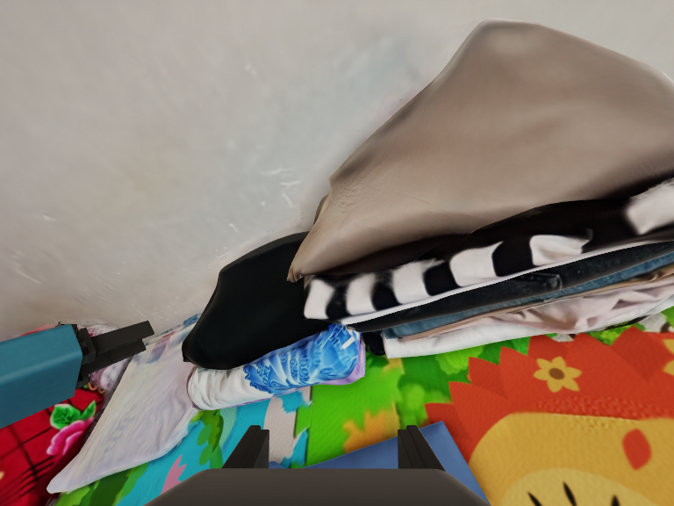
[request] Which has the larger distance to the camera, the folded taupe fabric at pixel 479,139 or the surface at 366,148?
[reply] the surface at 366,148
[request] camera to the folded pale pink garment at pixel 605,315 distance pls
(Unit: inches)
[reply] 8.4 in
[request] Find the distance between the surface at 103,160 and the camera. (Unit: inches)
[reply] 18.0 in
